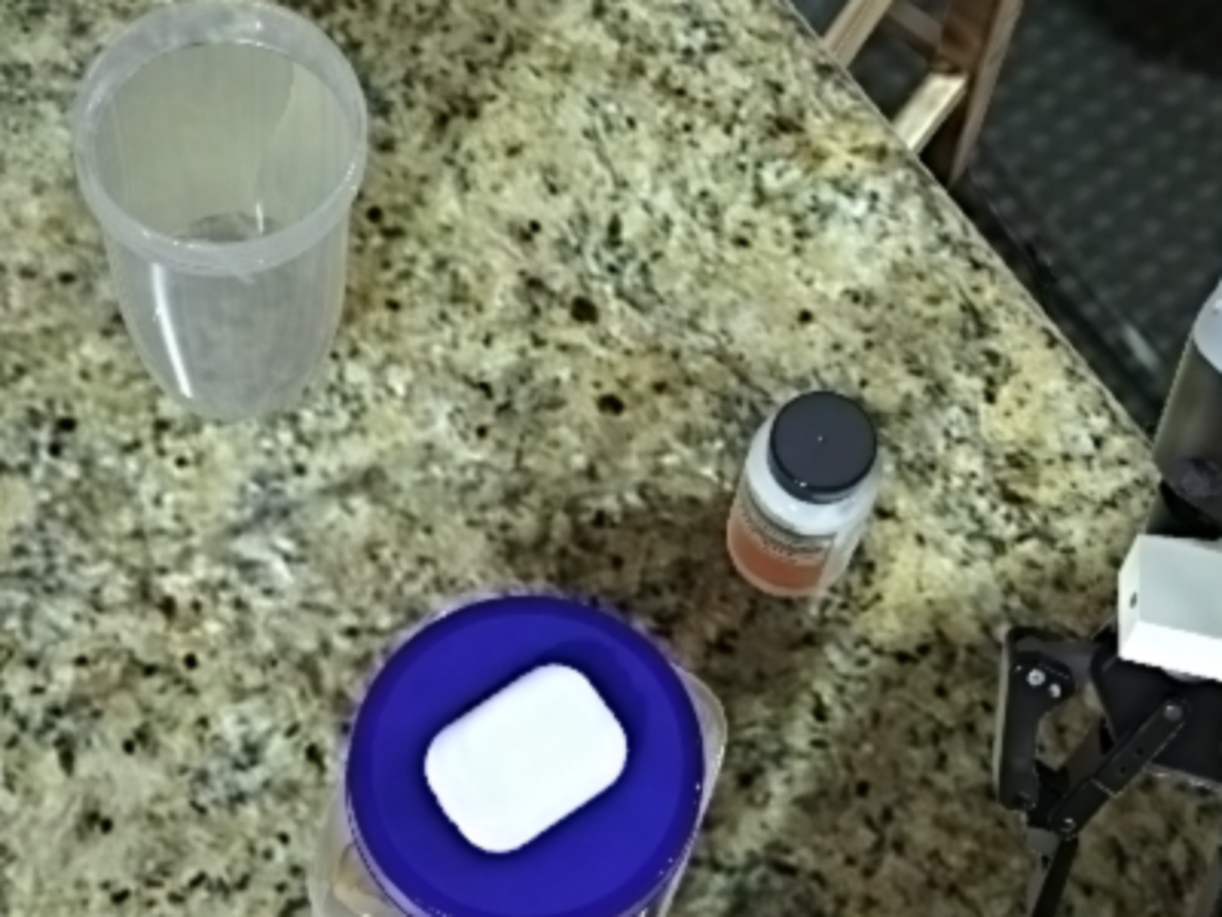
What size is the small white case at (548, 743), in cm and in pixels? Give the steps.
Physical size ~ 5.9 cm
Endpoints: (446, 811), (604, 706)
Apparent size = sqrt((604 - 446)**2 + (811 - 706)**2) = 190 px
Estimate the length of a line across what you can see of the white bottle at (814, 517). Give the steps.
Physical size ~ 4.9 cm
Endpoints: (736, 492), (861, 532)
Apparent size = sqrt((861 - 736)**2 + (532 - 492)**2) = 131 px
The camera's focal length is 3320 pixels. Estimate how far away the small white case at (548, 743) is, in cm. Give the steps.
Depth = focal length * physical size / apparent size = 3320 * 5.9 / 190 = 103.1 cm
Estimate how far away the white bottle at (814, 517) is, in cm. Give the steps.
Depth = focal length * physical size / apparent size = 3320 * 4.9 / 131 = 124.2 cm
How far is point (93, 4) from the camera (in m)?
1.347
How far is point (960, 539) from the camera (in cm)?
130.8
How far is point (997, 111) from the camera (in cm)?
250.5
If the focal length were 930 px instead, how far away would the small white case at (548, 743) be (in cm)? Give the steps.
Depth = focal length * physical size / apparent size = 930 * 5.9 / 190 = 28.9 cm
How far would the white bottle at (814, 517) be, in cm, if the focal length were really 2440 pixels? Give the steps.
Depth = focal length * physical size / apparent size = 2440 * 4.9 / 131 = 91.3 cm
